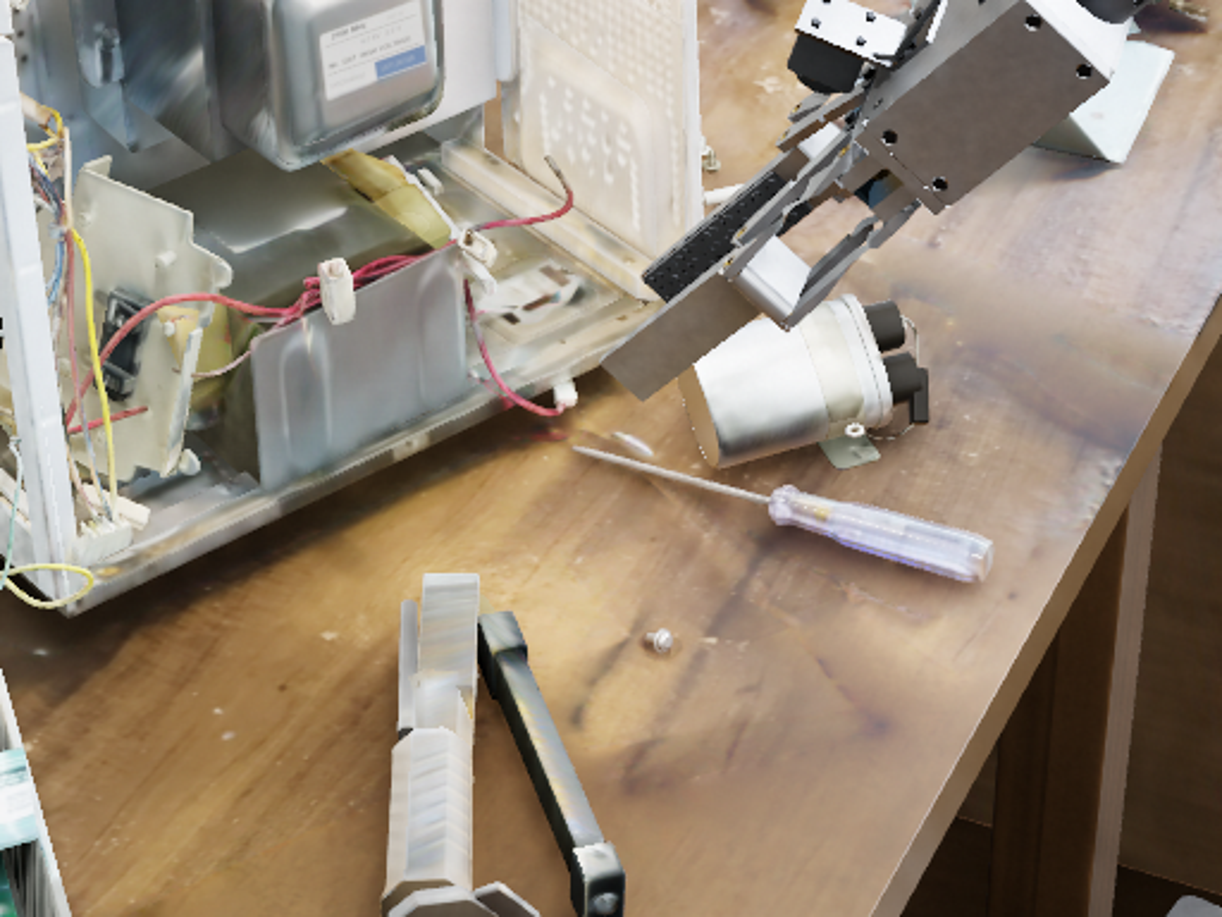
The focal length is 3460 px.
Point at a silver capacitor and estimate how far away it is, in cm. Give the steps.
Location: (767, 383)
Opposite edges: (692, 427), (918, 360)
Size in pixels = sqrt((918 - 692)**2 + (427 - 360)**2) = 236 px
Physical size ~ 9.4 cm
Distance = focal length * physical size / size in pixels = 3460 * 9.4 / 236 = 137.8 cm
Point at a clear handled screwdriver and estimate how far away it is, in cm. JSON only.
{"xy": [948, 557], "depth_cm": 130.0}
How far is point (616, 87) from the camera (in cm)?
140.2
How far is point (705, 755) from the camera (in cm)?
123.5
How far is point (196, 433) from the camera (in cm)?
135.6
